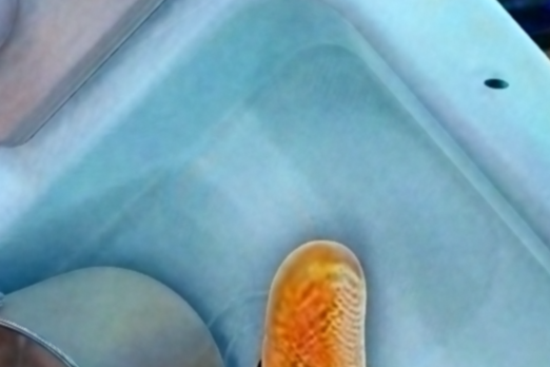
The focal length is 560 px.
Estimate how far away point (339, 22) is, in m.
0.143
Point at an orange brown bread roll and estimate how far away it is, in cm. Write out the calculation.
Pixel: (317, 307)
Edges: (261, 358), (365, 364)
Apparent size = sqrt((365 - 261)^2 + (364 - 358)^2) = 104 px
Physical size: about 3.2 cm
Distance from the camera = focal length * physical size / apparent size = 560 * 3.2 / 104 = 17.2 cm
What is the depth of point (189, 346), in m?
0.180
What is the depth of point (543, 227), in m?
0.121
